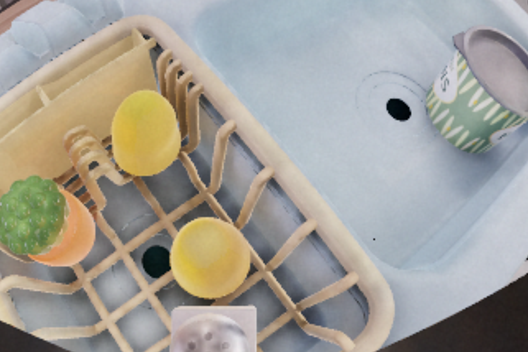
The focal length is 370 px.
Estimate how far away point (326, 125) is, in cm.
21.3
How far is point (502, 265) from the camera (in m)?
0.14
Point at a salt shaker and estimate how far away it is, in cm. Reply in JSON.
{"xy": [214, 344], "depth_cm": 10.0}
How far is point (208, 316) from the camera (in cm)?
10.5
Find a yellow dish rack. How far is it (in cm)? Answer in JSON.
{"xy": [43, 111], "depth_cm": 14.7}
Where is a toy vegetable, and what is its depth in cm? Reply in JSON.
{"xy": [40, 217], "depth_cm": 12.6}
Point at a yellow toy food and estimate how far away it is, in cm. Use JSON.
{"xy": [226, 254], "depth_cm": 14.9}
